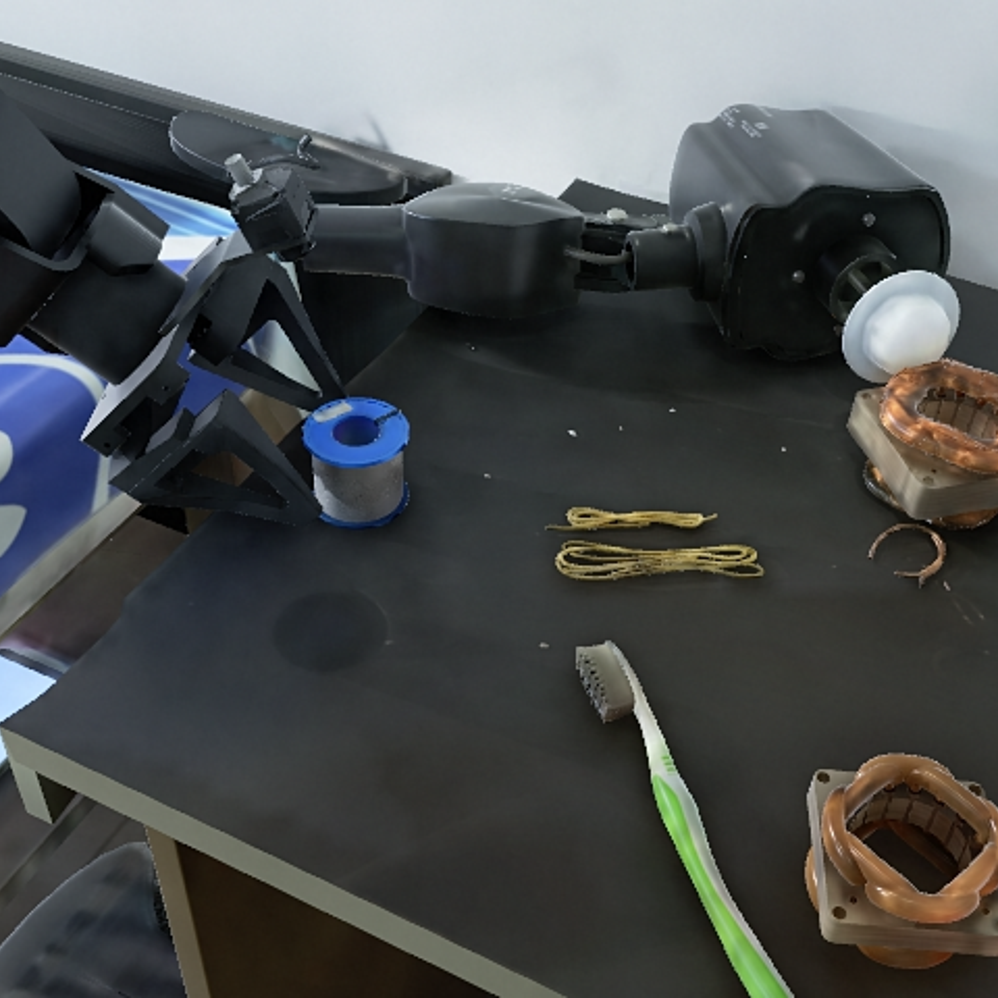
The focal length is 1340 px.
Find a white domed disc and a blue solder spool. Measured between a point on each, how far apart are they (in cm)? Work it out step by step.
White domed disc: pixel (907, 335), depth ≈ 65.2 cm
Blue solder spool: pixel (375, 497), depth ≈ 62.3 cm
Offset across the image ≈ 26.8 cm
Depth offset = 65.2 - 62.3 = 2.9 cm
Straight-line distance = √(offset across the image² + depth offset²) = √(26.8² + 2.9²) = 27.0 cm
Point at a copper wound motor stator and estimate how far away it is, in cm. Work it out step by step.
Pixel: (870, 907)
Edge pixels: (905, 755), (911, 968)
Size in pixels = √((911 - 905)² + (968 - 755)²) = 213 px
Actual size ≈ 7.5 cm
Depth = focal length × actual size / size in pixels = 1340 × 7.5 / 213 = 47.2 cm
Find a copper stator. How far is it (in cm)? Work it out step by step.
Pixel: (940, 437)
Edge pixels: (925, 364), (981, 525)
Size in pixels = √((981 - 925)² + (525 - 364)²) = 170 px
Actual size ≈ 8.4 cm
Depth = focal length × actual size / size in pixels = 1340 × 8.4 / 170 = 66.2 cm
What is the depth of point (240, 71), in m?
0.991
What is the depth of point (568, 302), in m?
0.756
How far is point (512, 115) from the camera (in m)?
0.912
